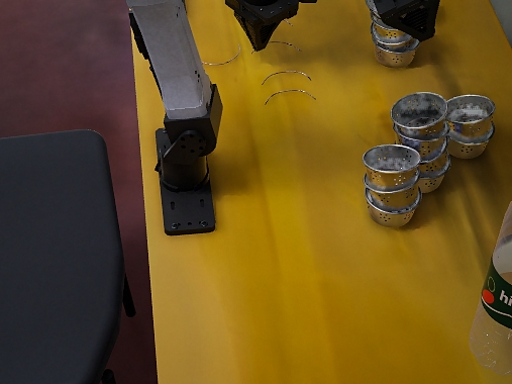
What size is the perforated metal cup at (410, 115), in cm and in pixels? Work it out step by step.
True size ≈ 7.1 cm
Edges: (390, 115), (445, 115)
Size in the image = 445 - 390 = 55 px
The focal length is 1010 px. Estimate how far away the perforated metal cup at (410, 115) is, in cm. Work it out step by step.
Depth = focal length · true size / size in the image = 1010 · 7.1 / 55 = 130.4 cm
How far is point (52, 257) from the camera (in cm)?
172.2
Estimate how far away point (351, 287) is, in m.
1.286
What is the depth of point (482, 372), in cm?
119.5
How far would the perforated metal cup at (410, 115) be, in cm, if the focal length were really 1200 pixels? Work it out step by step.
Depth = focal length · true size / size in the image = 1200 · 7.1 / 55 = 154.9 cm
